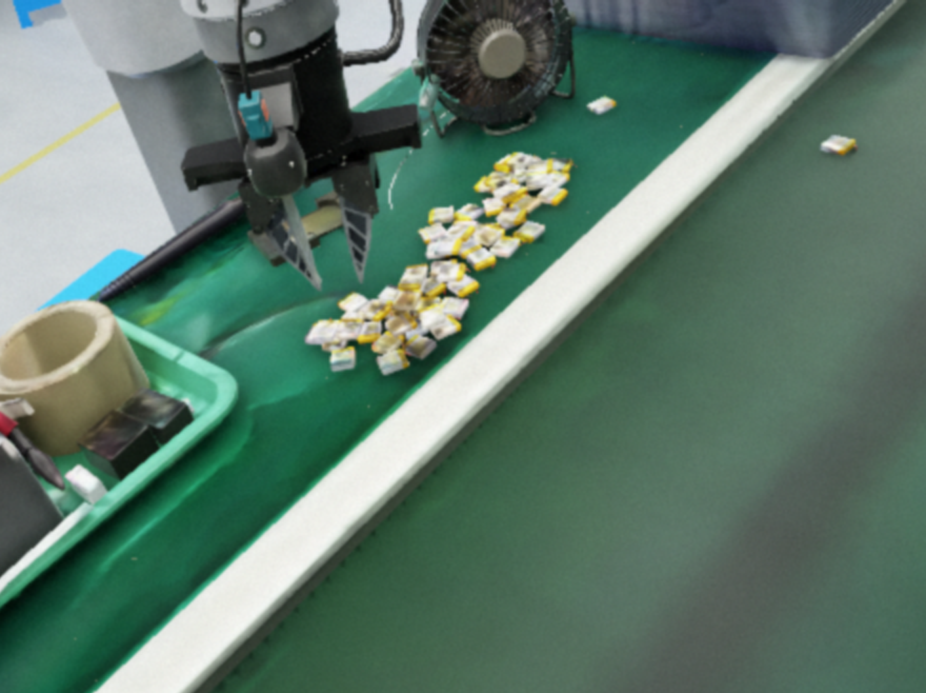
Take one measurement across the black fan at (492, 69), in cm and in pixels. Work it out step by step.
True size ≈ 14.2 cm
Edges: (412, 69), (575, 69)
Size in the image = 575 − 412 = 163 px
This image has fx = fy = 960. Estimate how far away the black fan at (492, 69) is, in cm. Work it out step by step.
Depth = focal length × true size ÷ size in the image = 960 × 14.2 ÷ 163 = 83.6 cm
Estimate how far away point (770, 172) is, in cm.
71.6
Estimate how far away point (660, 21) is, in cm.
87.0
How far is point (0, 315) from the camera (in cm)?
234.9
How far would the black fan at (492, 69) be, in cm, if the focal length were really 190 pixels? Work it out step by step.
Depth = focal length × true size ÷ size in the image = 190 × 14.2 ÷ 163 = 16.6 cm
